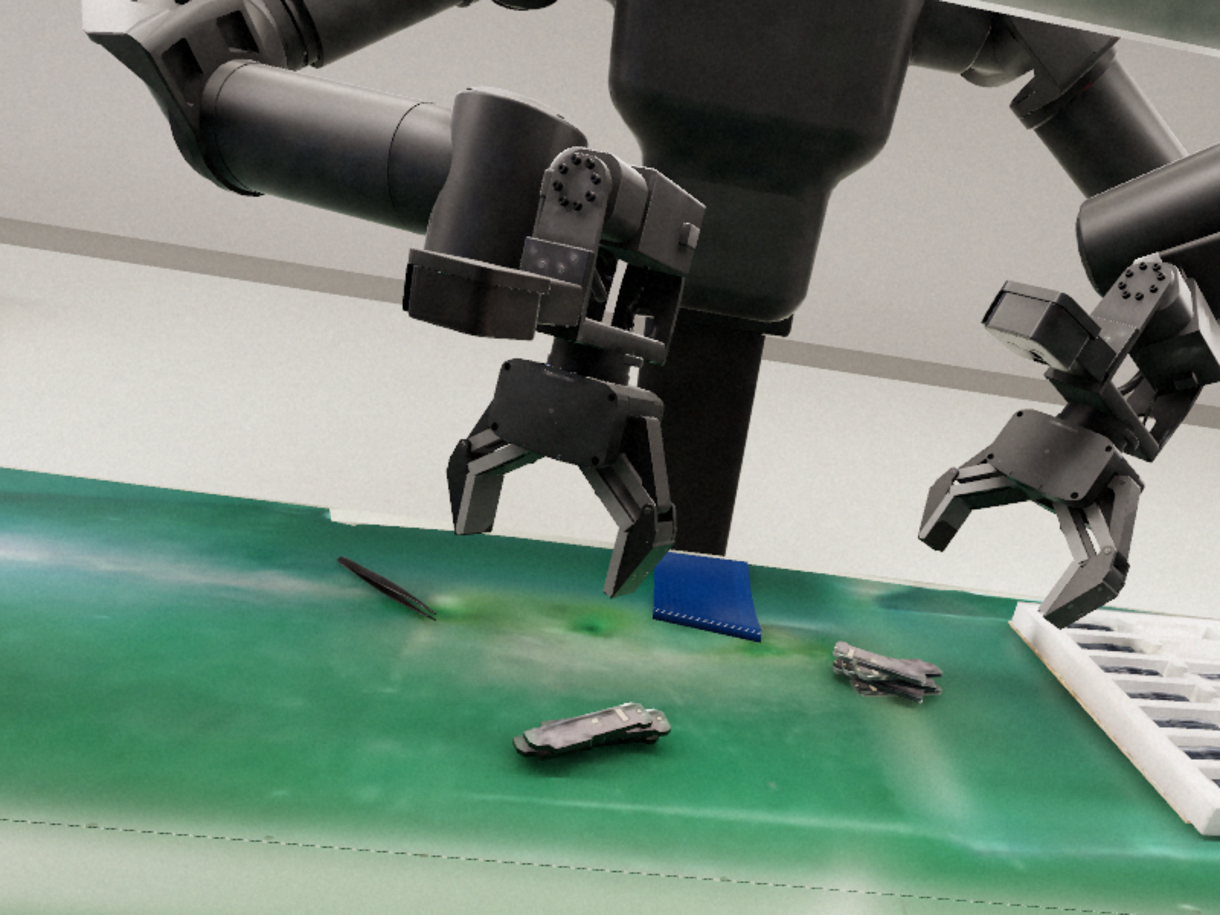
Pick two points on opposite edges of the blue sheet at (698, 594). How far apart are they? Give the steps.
Real size ≈ 8.7 cm
Endpoints: (654, 589), (753, 602)
Apparent size = √((753 − 654)² + (602 − 589)²) = 100 px
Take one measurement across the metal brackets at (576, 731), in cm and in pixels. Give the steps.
Real size ≈ 7.7 cm
Endpoints: (528, 745), (648, 713)
Apparent size = √((648 − 528)² + (745 − 713)²) = 124 px
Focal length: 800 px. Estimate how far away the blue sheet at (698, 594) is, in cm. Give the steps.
Distance from the camera = focal length × real size ÷ apparent size = 800 × 8.7 ÷ 100 = 69.6 cm
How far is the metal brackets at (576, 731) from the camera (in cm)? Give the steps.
Distance from the camera = focal length × real size ÷ apparent size = 800 × 7.7 ÷ 124 = 49.7 cm
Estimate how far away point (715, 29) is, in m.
0.66
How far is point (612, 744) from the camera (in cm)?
50.0
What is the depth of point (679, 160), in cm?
72.0
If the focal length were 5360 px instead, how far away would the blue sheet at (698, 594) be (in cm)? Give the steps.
Distance from the camera = focal length × real size ÷ apparent size = 5360 × 8.7 ÷ 100 = 466.3 cm
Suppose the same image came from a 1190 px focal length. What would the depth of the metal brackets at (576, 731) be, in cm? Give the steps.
Distance from the camera = focal length × real size ÷ apparent size = 1190 × 7.7 ÷ 124 = 73.9 cm
